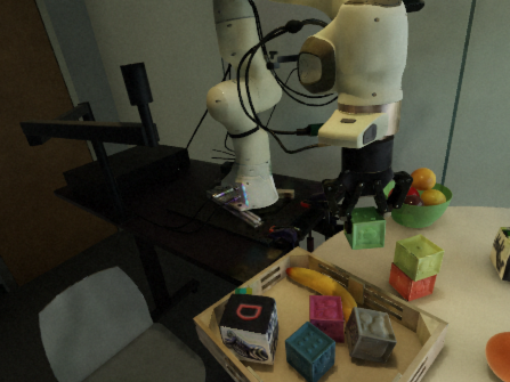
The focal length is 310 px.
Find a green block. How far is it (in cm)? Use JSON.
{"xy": [367, 237], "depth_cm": 52.5}
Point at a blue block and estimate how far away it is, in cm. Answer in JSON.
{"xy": [307, 352], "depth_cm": 45.5}
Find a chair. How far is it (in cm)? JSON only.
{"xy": [103, 320], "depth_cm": 126.5}
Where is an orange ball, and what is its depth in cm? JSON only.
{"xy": [509, 348], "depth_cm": 41.0}
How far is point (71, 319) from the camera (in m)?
1.173
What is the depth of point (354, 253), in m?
0.721
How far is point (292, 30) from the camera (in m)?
0.473
